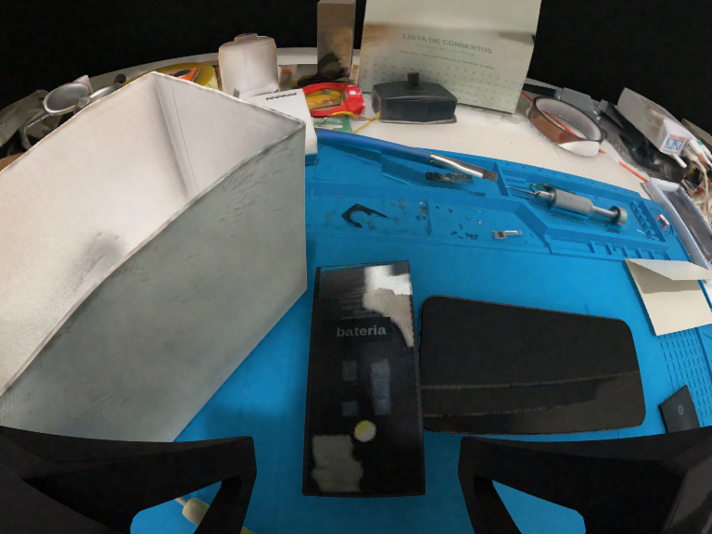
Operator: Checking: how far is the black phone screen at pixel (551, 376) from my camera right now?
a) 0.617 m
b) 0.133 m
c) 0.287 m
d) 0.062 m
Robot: b) 0.133 m
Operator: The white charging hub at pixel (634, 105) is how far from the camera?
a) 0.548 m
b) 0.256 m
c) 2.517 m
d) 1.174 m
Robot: b) 0.256 m
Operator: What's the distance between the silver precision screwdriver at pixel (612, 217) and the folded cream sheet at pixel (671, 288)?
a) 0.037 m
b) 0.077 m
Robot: b) 0.077 m
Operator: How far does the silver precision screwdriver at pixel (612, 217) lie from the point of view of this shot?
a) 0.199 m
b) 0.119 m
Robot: a) 0.199 m
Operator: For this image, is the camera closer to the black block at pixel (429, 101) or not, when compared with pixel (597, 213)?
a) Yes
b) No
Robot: b) No
